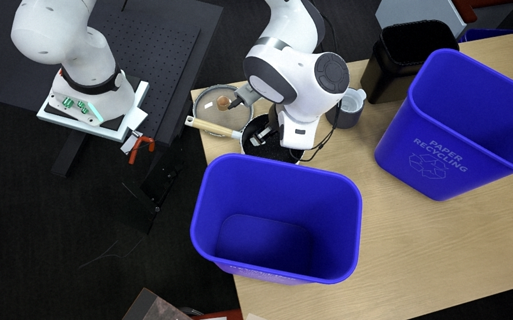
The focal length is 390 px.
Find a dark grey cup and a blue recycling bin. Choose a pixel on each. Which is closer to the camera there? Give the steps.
Dark grey cup: at (342, 122), depth ≈ 107.0 cm
Blue recycling bin: at (254, 196), depth ≈ 86.5 cm
Compare the depths: 86.5 < 107.0
Closer to the camera: blue recycling bin
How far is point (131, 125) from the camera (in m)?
1.035
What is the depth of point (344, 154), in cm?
107.0
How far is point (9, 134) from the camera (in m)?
1.817
